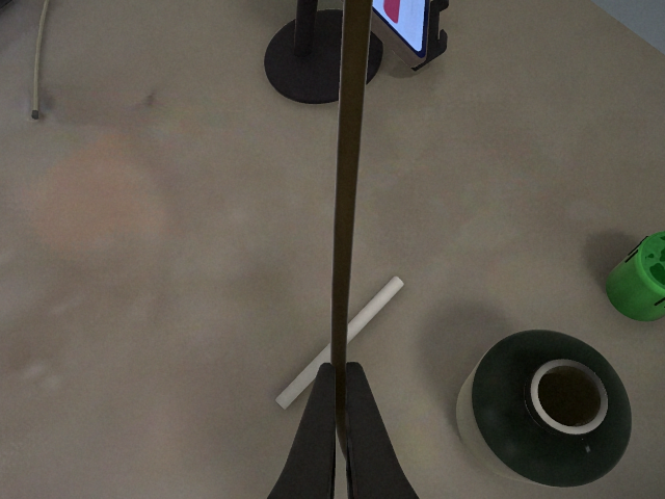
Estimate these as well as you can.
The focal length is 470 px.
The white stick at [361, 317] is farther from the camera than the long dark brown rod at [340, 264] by 200 mm.
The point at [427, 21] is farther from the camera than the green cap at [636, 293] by 98 mm.
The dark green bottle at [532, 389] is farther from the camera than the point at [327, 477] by 90 mm.
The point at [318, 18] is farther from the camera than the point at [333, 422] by 306 mm.
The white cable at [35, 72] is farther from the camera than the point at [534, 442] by 251 mm.
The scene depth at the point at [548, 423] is 162 mm.
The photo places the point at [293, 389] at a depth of 275 mm.
